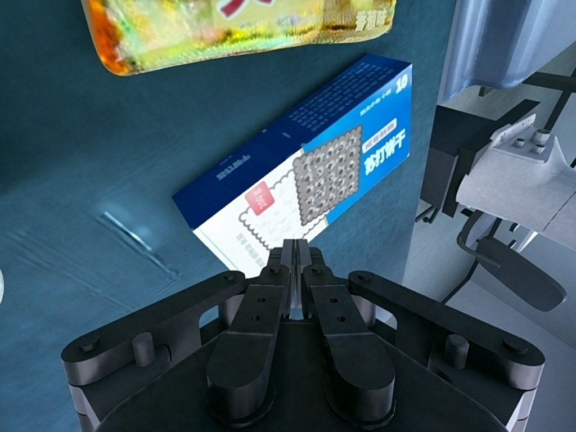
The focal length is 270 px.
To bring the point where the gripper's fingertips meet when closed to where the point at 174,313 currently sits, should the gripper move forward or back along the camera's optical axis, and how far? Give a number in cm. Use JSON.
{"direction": "back", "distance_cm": 6.7}

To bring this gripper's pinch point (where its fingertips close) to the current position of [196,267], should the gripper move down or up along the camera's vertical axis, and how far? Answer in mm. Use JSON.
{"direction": "down", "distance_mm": 26}

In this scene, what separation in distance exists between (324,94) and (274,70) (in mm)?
48

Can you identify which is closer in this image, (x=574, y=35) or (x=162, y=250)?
(x=162, y=250)

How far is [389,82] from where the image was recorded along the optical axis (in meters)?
0.209

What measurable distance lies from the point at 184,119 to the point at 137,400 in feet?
0.556

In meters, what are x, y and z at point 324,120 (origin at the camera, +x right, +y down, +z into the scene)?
(0.028, -0.073, 0.204)

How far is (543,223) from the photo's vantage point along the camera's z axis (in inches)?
17.30

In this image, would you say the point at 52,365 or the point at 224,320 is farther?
the point at 52,365

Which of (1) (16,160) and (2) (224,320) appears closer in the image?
(2) (224,320)

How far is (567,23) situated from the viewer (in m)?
0.384

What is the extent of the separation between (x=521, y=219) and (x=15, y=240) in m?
0.648

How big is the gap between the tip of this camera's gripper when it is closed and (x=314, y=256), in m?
0.017

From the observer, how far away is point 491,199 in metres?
0.486

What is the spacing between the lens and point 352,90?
0.216 m

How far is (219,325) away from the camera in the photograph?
109 mm

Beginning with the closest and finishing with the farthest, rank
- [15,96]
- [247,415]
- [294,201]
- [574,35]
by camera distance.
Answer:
[247,415] < [15,96] < [294,201] < [574,35]

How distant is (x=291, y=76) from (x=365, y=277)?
0.175 m

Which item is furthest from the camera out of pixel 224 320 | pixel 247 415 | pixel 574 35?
pixel 574 35

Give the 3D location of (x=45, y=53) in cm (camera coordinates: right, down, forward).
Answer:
(-11.8, -8.0, 13.1)

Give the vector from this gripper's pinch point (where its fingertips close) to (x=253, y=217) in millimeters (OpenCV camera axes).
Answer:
(-30, -23, 50)

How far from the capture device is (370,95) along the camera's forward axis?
0.205 metres

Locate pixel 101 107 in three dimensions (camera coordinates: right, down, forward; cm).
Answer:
(-10.7, -6.2, 15.5)

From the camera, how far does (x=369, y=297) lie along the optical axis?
0.098m

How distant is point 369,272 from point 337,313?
39 millimetres

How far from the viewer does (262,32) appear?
5.27 inches
